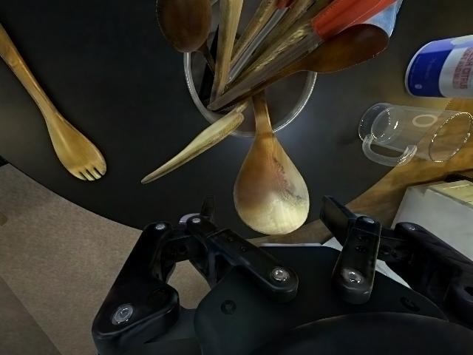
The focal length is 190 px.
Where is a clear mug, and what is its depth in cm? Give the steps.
Pixel: (407, 127)
Endpoints: (412, 158), (417, 107)
Apparent size = sqrt((417 - 412)**2 + (158 - 107)**2) = 51 px
Physical size ~ 9.9 cm
Depth = focal length * physical size / apparent size = 190 * 9.9 / 51 = 36.9 cm
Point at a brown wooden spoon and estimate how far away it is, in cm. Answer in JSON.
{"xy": [375, 40], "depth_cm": 16.0}
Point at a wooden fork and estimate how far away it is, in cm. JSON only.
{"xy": [88, 158], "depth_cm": 32.6}
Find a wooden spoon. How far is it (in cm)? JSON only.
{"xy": [277, 191], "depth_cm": 17.7}
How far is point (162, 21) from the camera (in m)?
0.130
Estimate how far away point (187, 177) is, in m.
0.400
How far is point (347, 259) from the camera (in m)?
0.076
